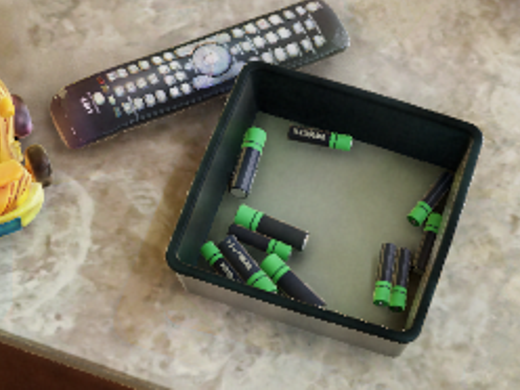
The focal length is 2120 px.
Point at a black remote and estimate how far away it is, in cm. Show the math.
Location: (212, 70)
Endpoints: (54, 122), (339, 20)
Size in the image = √((339 − 54)² + (122 − 20)²) = 303 px
Actual size ≈ 21.3 cm
Depth = focal length × actual size / size in the image = 2120 × 21.3 / 303 = 149.0 cm
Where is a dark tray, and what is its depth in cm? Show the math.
Location: (374, 196)
Endpoints: (199, 165), (450, 247)
Size in the image = √((450 − 199)² + (247 − 165)²) = 264 px
Actual size ≈ 17.2 cm
Depth = focal length × actual size / size in the image = 2120 × 17.2 / 264 = 138.1 cm
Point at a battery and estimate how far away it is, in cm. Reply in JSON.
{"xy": [246, 273], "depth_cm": 138.6}
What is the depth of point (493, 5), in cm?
152.7
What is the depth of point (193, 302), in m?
1.396
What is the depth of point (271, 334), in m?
1.384
